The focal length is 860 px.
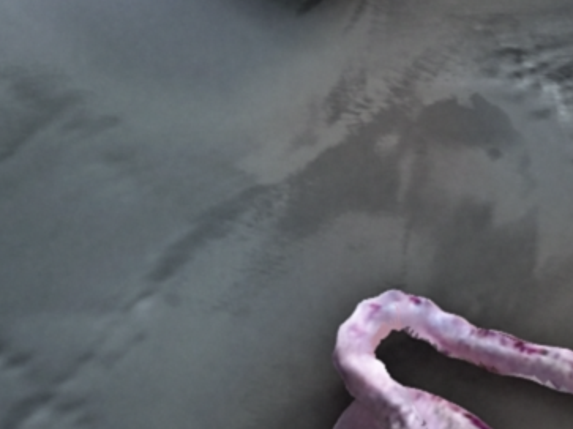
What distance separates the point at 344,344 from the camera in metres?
0.164

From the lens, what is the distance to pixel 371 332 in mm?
167

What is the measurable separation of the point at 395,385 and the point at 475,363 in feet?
0.080

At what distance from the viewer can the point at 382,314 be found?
0.170m

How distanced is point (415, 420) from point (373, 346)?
0.017 m

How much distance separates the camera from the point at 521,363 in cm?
17.3

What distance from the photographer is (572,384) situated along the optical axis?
17.3 cm

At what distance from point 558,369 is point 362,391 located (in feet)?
0.137

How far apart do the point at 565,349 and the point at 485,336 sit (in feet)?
0.056

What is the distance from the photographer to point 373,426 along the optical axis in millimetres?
159

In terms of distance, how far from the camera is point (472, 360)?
0.574ft

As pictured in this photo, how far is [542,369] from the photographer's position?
17.3 cm

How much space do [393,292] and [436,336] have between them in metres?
0.012

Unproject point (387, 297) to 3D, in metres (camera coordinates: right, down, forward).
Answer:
(0.020, 0.017, 0.173)

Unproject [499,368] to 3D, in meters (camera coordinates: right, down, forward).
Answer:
(0.042, 0.031, 0.174)

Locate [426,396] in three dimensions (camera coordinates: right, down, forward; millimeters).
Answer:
(26, 34, 160)

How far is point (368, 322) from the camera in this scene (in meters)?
0.167
